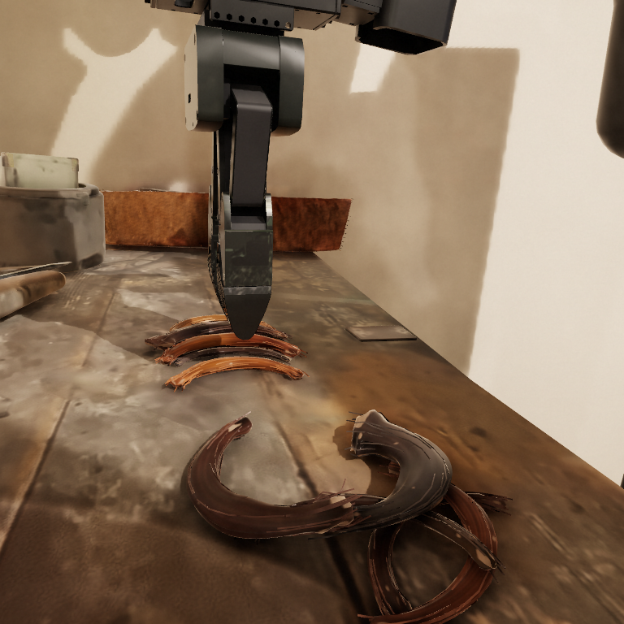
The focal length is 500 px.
Question: Give the depth of the hammer seen at [13, 287] relative to the camera. I need it in mm.
Answer: About 398 mm.

Question: Of point [522, 393] and point [6, 129], is the latter farther from the camera? Write 1 for yes and 0 for no.
Answer: 0

Question: Which one is farther, camera-wise: point [505, 353] or point [28, 271]?
Answer: Point [505, 353].

Question: Estimate the camera's range to point [604, 238]. I need it in mm.
Answer: About 994 mm.

Question: From where the camera is, is point [518, 297] the more distant one compared to point [205, 446]? Write 1 for yes and 0 for no.
Answer: 1

Question: Point [6, 129] and point [604, 238]: distance (mm)?
Answer: About 1061 mm.

Question: Give an estimate of the distance between the hammer seen at [13, 287] and point [522, 393]. I need it in mm.
Answer: About 978 mm.

